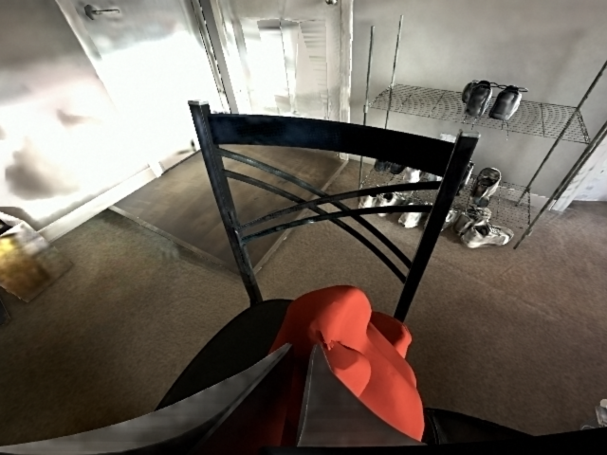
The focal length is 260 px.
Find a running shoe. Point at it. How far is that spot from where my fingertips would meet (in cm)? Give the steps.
Where the fingertips would meet: at (303, 351), depth ≈ 11.2 cm
Running shoe: at (477, 238), depth ≈ 135.7 cm
Forward = object depth - fingertip depth = 135.7 - 11.2 = 124.5 cm
Right of the fingertips ≈ 75.4 cm
Down from the fingertips ≈ 0.3 cm
Distance = √(forward² + right² + down²) = √(124.5² + 75.4² + 0.3²) = 145.6 cm
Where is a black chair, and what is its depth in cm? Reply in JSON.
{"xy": [446, 162], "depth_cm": 38.2}
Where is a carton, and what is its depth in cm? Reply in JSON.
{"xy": [27, 269], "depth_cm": 119.1}
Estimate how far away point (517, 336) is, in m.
1.063
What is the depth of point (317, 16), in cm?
158.7
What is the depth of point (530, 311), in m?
1.140
